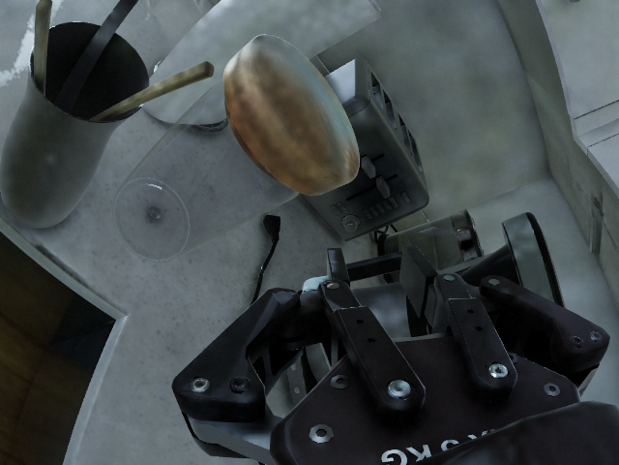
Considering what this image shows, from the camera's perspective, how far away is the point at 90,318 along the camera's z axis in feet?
1.172

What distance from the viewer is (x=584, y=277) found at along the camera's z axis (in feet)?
1.784

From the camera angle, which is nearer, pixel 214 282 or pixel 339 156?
pixel 339 156

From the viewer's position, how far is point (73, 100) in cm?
16.5

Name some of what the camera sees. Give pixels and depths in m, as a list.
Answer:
- wooden utensil [40,46]: 0.085 m

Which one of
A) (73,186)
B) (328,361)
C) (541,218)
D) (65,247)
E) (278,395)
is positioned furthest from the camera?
(541,218)

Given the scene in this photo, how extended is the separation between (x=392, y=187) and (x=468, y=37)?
1.362ft

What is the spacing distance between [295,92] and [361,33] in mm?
561

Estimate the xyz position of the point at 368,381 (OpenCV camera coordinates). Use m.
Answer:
(0.013, 0.034, 0.066)

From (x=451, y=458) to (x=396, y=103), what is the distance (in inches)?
31.18

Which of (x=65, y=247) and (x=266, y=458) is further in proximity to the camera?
(x=65, y=247)

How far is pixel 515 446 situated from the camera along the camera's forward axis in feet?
0.090

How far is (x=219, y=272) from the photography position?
0.372 meters

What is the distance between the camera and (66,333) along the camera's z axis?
1.575ft

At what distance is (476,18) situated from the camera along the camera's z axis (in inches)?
20.65

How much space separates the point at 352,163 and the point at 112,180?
247 mm

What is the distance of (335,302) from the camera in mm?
105

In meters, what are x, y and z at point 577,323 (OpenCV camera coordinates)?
(0.091, 0.031, 0.078)
